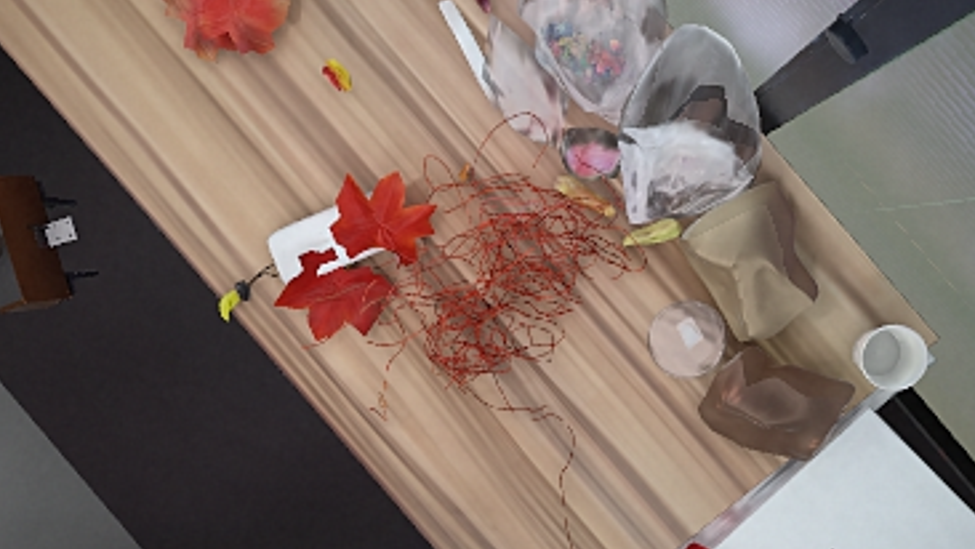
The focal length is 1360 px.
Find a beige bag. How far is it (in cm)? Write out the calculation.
Position in the image: (736, 241)
Opposite edges: (721, 204), (791, 319)
Size in the image = √((791 − 721)² + (319 − 204)²) = 135 px
True size ≈ 14.9 cm
Distance from the camera = focal length × true size ÷ size in the image = 1360 × 14.9 ÷ 135 = 150.1 cm
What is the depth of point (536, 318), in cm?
156.8
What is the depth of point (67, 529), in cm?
247.7
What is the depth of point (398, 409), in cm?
161.6
